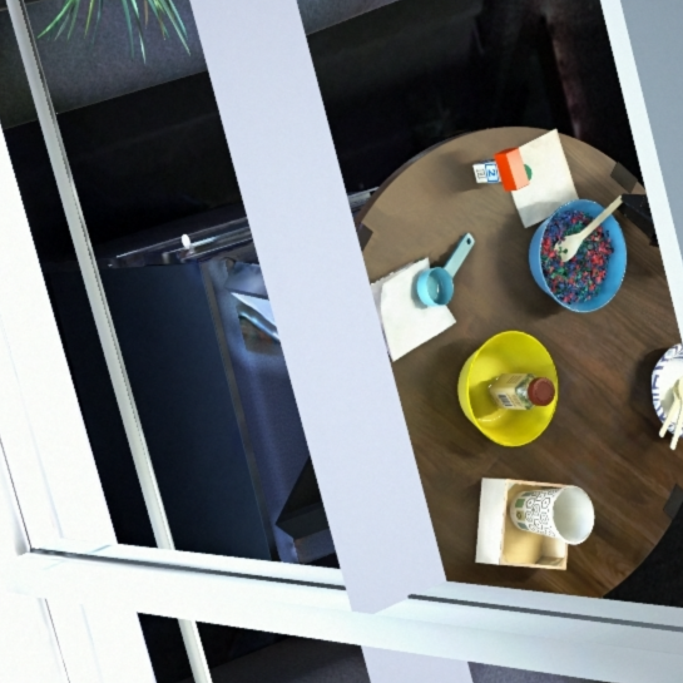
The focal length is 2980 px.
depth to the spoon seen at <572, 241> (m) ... 4.65
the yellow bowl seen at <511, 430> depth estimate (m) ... 4.60
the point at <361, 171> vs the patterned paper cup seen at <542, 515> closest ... patterned paper cup seen at <542, 515>
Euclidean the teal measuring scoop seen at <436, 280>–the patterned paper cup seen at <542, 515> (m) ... 0.39
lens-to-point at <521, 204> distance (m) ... 4.65
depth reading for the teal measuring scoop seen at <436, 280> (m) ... 4.55
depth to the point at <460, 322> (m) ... 4.58
